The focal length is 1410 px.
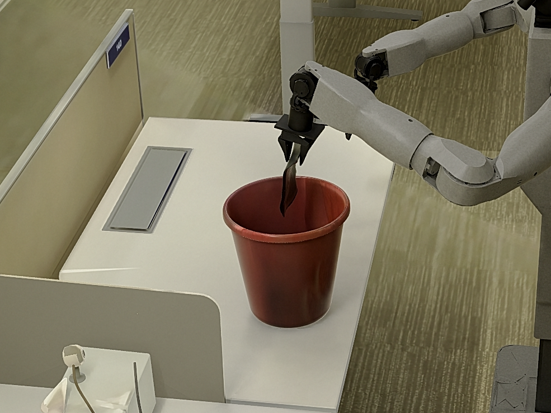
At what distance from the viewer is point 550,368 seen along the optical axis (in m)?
3.87

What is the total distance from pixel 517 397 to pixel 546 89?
1008mm

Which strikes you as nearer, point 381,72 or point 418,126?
point 418,126

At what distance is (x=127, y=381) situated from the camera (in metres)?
3.03

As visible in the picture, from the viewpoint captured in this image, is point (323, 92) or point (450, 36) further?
point (450, 36)

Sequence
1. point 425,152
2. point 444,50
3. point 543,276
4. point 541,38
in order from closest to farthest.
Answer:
point 425,152
point 541,38
point 543,276
point 444,50

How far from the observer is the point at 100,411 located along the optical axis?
9.664 ft

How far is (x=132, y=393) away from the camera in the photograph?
2997 millimetres

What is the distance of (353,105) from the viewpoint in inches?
121.99

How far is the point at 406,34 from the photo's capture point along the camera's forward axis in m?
3.90

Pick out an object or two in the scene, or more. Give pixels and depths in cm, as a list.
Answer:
- dark grey crumpled sheet (288,177): 334.1 cm
- grey cable flap lid (135,209): 397.3 cm
- red wastebasket (310,237): 325.8 cm

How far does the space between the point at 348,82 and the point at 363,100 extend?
6.5cm

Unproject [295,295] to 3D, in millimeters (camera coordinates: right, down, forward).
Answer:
(47, 212, 3370)

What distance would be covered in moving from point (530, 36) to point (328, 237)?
2.234ft

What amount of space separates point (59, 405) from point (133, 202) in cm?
114.6

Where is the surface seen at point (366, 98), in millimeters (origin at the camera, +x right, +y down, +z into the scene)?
(200, -238, 3120)

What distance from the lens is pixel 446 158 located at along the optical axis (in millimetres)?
3013

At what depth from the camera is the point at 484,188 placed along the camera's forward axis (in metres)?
3.00
